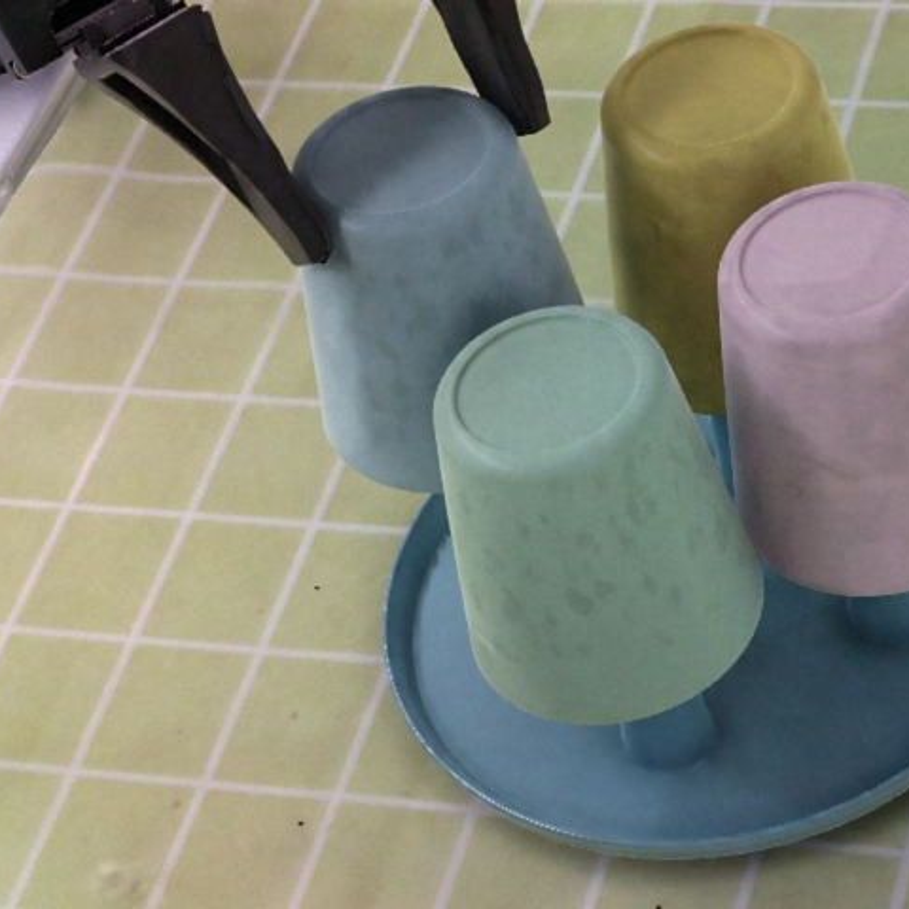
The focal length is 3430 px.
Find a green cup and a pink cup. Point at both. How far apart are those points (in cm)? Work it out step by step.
Green cup: pixel (608, 555), depth ≈ 80.7 cm
Pink cup: pixel (862, 288), depth ≈ 81.3 cm
Gap across the image ≈ 8.7 cm
Depth gap = 81.3 - 80.7 = 0.6 cm
Total distance = √(gap across the image² + depth gap²) = √(8.7² + 0.6²) = 8.7 cm
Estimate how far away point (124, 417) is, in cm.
103.1
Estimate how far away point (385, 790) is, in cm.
91.3
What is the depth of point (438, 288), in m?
0.835
